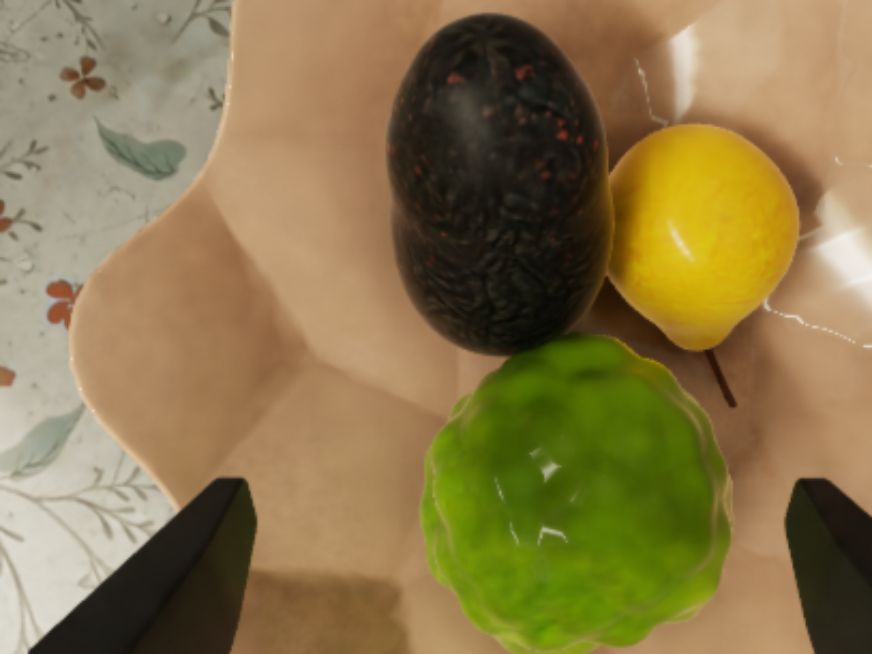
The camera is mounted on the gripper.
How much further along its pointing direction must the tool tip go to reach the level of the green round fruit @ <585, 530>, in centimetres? 2.7 centimeters
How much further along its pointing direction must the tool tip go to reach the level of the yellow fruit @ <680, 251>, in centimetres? 8.8 centimeters
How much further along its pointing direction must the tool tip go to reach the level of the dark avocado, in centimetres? 6.5 centimeters
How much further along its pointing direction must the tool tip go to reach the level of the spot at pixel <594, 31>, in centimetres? 14.5 centimeters
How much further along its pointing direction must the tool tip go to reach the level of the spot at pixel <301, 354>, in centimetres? 8.8 centimeters
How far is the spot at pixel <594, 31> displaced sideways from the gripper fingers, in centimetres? 2.2 centimeters to the right
